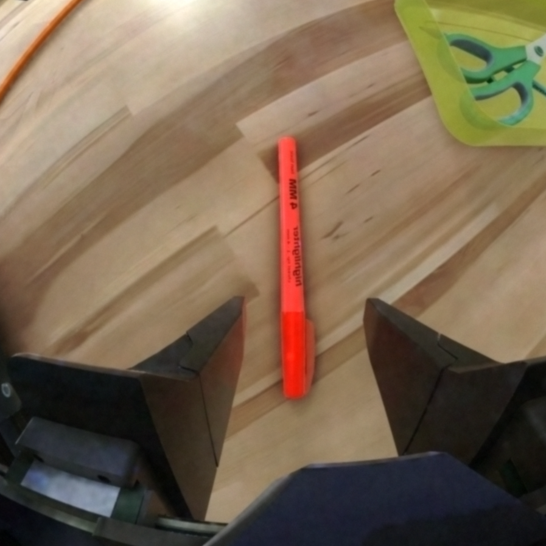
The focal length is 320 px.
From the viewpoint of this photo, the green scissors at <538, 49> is 14.5 centimetres away.
